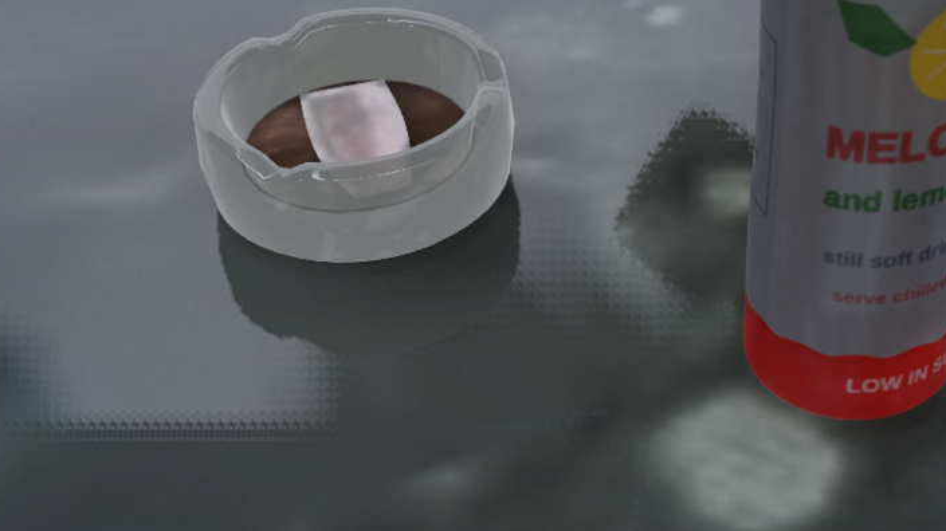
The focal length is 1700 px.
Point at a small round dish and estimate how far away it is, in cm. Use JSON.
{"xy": [467, 145], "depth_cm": 53.3}
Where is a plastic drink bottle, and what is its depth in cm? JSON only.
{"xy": [858, 215], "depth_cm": 42.2}
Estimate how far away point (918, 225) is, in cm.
42.4
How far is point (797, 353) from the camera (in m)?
0.460
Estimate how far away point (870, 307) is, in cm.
44.0
